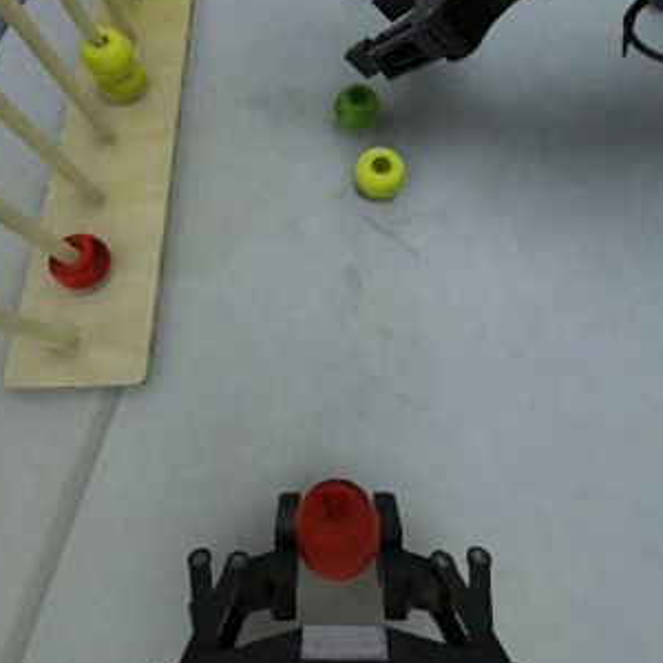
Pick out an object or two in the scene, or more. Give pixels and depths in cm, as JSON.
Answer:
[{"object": "wooden bead post stand", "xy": [91, 328], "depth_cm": 24.2}]

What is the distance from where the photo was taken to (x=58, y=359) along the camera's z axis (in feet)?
0.79

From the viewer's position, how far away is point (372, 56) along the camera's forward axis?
195mm

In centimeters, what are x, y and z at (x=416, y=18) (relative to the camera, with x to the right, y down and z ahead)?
(3.6, -13.3, 16.6)

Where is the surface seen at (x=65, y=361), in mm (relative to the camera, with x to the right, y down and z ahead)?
(-131, 5, 240)

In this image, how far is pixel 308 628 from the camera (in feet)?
0.48

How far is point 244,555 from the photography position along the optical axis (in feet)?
0.56

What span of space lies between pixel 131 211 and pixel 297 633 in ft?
0.67

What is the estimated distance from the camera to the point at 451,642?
167 millimetres

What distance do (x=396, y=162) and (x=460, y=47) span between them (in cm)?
7.9

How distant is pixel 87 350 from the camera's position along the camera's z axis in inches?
9.50

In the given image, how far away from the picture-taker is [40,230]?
0.640 feet

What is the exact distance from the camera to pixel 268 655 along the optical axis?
5.52 inches

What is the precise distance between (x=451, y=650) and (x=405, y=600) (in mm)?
27
